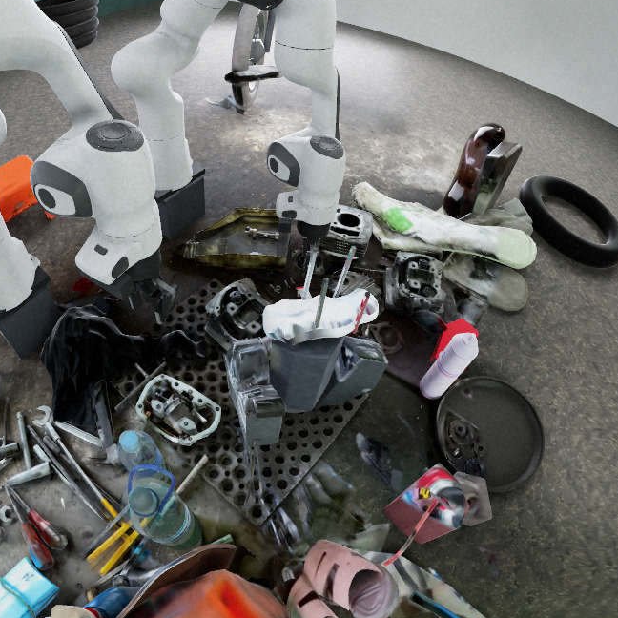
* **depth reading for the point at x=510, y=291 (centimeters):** 106.9
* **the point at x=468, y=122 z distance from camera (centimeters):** 182.5
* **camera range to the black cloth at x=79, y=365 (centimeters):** 73.6
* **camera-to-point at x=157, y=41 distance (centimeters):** 68.7
